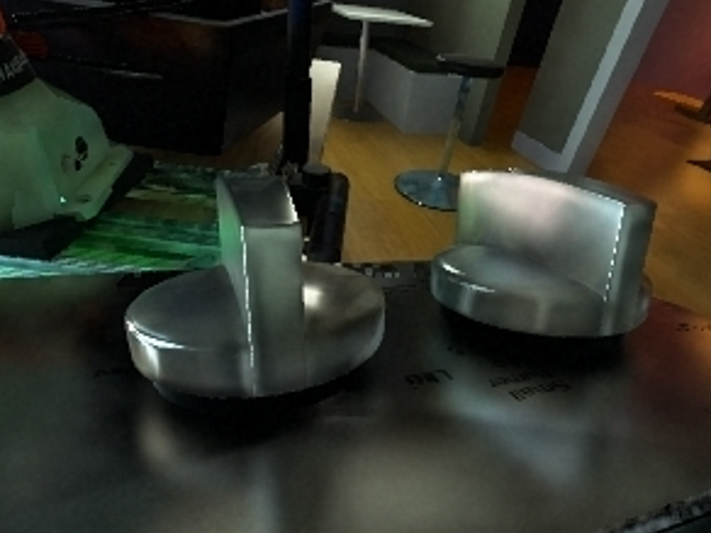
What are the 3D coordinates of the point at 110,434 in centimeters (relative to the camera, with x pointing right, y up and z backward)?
(-3.9, -2.6, -6.2)

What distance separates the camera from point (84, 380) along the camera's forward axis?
7.6 cm

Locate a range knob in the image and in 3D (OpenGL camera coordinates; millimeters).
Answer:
[281, 354], at (-11, -13, -60)

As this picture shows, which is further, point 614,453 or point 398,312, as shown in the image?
point 398,312

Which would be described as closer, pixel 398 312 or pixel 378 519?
pixel 378 519

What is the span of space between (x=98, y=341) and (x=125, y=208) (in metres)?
0.462

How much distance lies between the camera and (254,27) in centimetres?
45.9

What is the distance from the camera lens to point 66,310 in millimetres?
109

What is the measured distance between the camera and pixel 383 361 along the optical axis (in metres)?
0.084

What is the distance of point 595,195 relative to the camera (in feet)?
0.263

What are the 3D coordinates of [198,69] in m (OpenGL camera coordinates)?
(-0.172, 0.215, -0.438)

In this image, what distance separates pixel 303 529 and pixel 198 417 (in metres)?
0.028

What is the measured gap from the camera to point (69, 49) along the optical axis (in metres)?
0.434

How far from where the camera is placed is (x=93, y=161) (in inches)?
16.91

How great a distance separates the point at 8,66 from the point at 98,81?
0.166 metres

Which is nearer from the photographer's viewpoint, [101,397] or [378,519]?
[378,519]

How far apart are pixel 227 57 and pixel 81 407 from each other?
446 mm

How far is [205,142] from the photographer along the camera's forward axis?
1.705 ft
